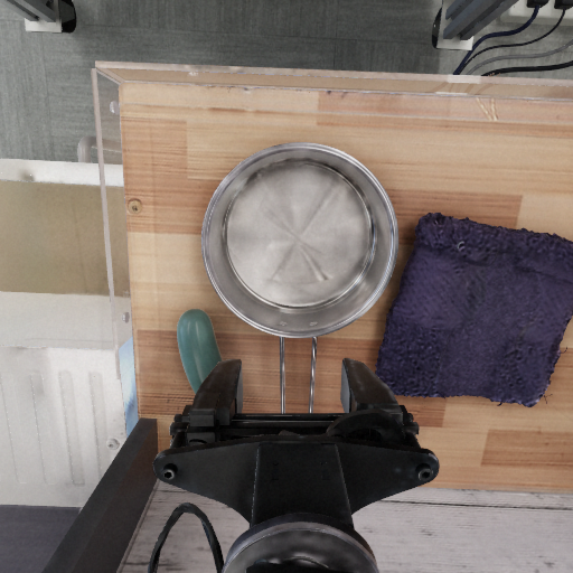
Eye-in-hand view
Distance of the purple folded towel at x=450, y=302 from the lens? Give it in centimeters.
Approximately 21.9 centimetres
Work out how far the silver metal pan at x=270, y=254 is from the camera's viewpoint. Give it in centimeters.
Approximately 22.3 centimetres
checking depth order, the surface at x=69, y=38 or the surface at x=383, y=266 nearer the camera?
The surface at x=383, y=266
Give an estimate of the distance between the surface at x=253, y=304 and the silver metal pan at x=270, y=254. Give it in centimeters.
Approximately 3.1 centimetres
I want the one farther from the camera, the surface at x=265, y=58 or the surface at x=372, y=255.
The surface at x=265, y=58
In terms of depth, which comes first from the camera: the surface at x=253, y=304 or the surface at x=262, y=2?
The surface at x=253, y=304
